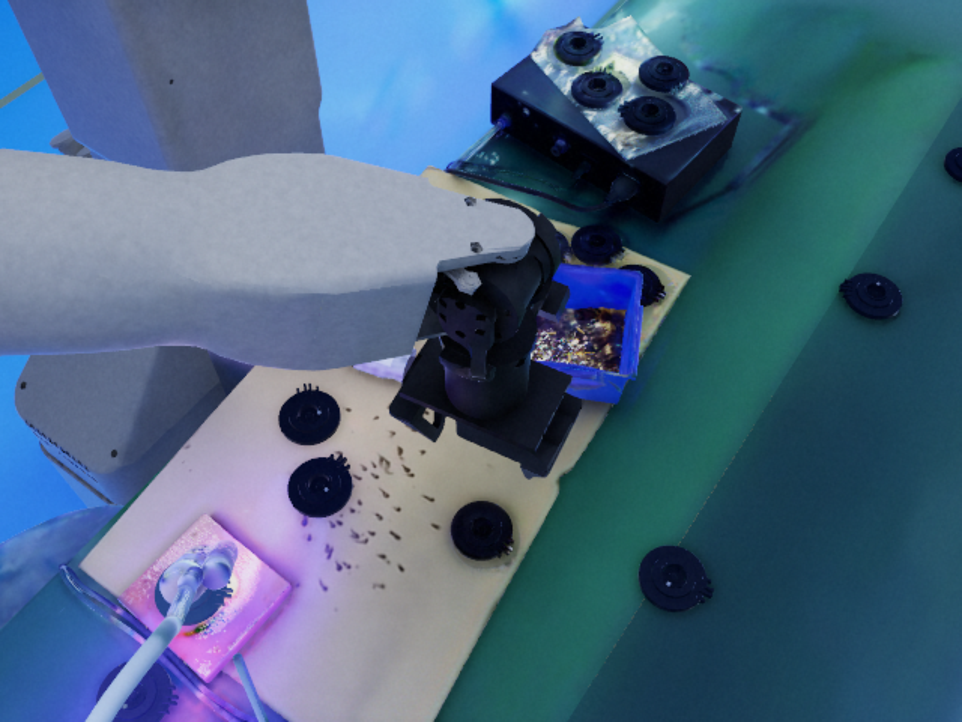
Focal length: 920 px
<question>Determine the physical width of the black disc at 665,588. (Unit: inches)</question>
<answer>Close to 2.1 in.</answer>
<question>How far does the camera sit from the silvery foil in inches?</question>
<answer>Roughly 39.9 in.</answer>
<question>What's the distance to the pink block from the camera position in inches?</question>
<answer>27.3 in, roughly.</answer>
